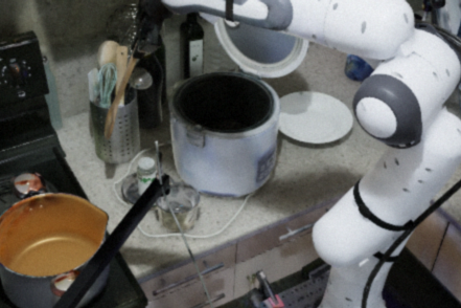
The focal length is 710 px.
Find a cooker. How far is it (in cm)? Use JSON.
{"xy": [236, 154], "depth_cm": 167.5}
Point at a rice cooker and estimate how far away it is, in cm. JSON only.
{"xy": [216, 110], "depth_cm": 188.0}
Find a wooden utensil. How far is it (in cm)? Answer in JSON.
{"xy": [109, 127], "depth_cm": 158.1}
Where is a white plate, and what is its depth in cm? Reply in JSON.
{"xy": [303, 108], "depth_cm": 206.5}
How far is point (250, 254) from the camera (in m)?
1.846
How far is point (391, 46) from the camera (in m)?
1.032
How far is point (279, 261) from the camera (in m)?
1.946
